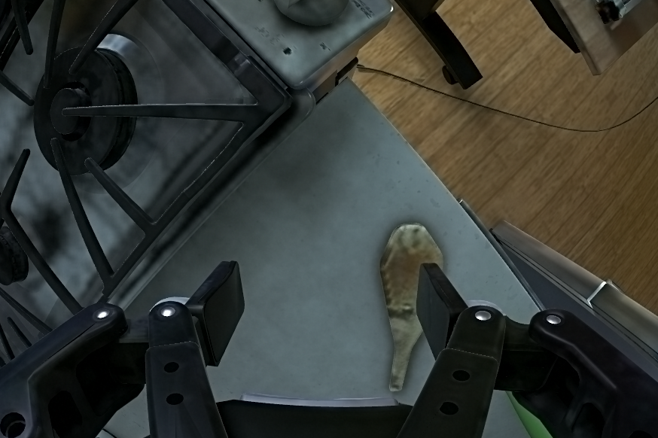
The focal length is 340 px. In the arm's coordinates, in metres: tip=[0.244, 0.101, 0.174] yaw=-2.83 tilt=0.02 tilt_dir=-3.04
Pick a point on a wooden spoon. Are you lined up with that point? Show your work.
Wooden spoon: at (403, 270)
Spot straight below the gripper: (331, 206)
Offset right in the image ≈ 0.056 m
Offset up in the image ≈ -0.050 m
Image right, in the arm's axes = (cos(yaw), sin(yaw)) = (cos(-2.83), sin(-2.83)) = (-0.952, -0.307)
Image up, in the arm's axes = (-sin(yaw), cos(yaw)) = (0.307, -0.952)
Move = offset right × image right + offset up × image up = 0.056 × (-0.952, -0.307) + (-0.050) × (0.307, -0.952) = (-0.069, 0.030) m
Target = tip + move = (0.244, 0.101) + (-0.069, 0.030) = (0.175, 0.131) m
Distance to move = √((-0.069)² + 0.030²) = 0.075 m
Lined up (within 0.02 m)? 0.075 ≥ 0.02, so no
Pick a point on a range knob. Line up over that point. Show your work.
Range knob: at (304, 1)
Spot straight below the gripper: (331, 206)
Offset right in the image ≈ -0.017 m
Offset up in the image ≈ 0.144 m
Image right, in the arm's axes = (cos(yaw), sin(yaw)) = (cos(-2.83), sin(-2.83)) = (-0.952, -0.307)
Image up, in the arm's axes = (-sin(yaw), cos(yaw)) = (0.307, -0.952)
Move = offset right × image right + offset up × image up = -0.017 × (-0.952, -0.307) + 0.144 × (0.307, -0.952) = (0.060, -0.132) m
Target = tip + move = (0.244, 0.101) + (0.060, -0.132) = (0.304, -0.031) m
Distance to move = √(0.060² + (-0.132)²) = 0.145 m
Lined up before moving (within 0.02 m)? 0.145 ≥ 0.02, so no
